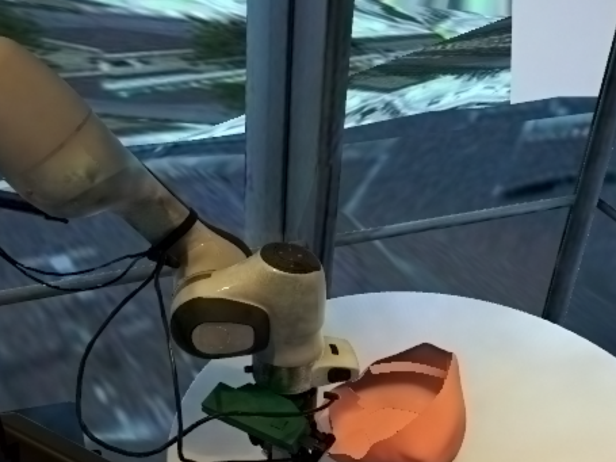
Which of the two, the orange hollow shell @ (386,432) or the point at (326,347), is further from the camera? orange hollow shell @ (386,432)
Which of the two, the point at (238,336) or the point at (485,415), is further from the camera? point at (485,415)
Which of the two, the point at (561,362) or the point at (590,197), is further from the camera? point at (590,197)
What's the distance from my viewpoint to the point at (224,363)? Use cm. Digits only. 154
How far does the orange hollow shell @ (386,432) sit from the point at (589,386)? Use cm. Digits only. 42
